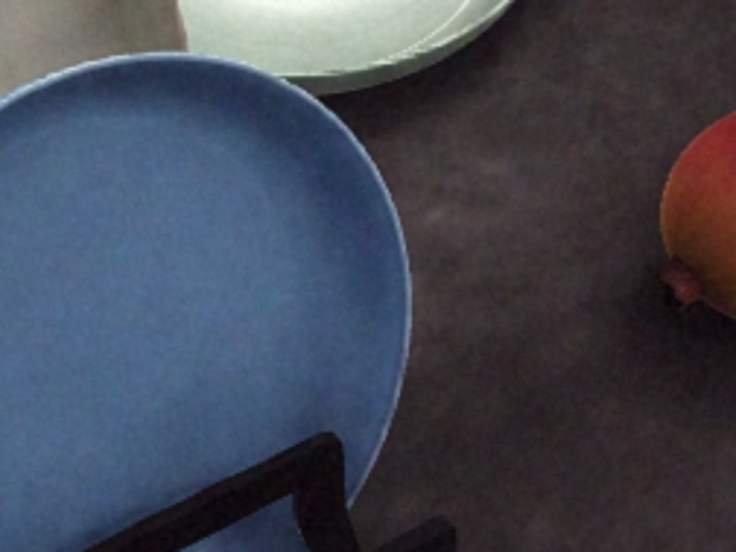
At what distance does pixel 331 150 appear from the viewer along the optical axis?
2.877 ft

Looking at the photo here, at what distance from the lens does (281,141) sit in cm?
87.8

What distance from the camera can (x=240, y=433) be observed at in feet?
2.997

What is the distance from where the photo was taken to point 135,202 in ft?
2.831

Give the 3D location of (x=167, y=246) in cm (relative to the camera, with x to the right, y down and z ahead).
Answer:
(-5.9, -0.9, 87.4)

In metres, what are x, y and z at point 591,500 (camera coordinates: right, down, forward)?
(0.071, 0.072, 0.956)

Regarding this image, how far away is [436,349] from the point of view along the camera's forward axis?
0.999 metres

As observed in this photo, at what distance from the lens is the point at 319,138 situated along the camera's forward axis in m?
0.874

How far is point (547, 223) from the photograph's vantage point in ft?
3.408

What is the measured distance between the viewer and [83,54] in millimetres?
975

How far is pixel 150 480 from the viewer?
2.955 feet

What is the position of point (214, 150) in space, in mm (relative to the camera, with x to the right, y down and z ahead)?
(-45, -37, 872)
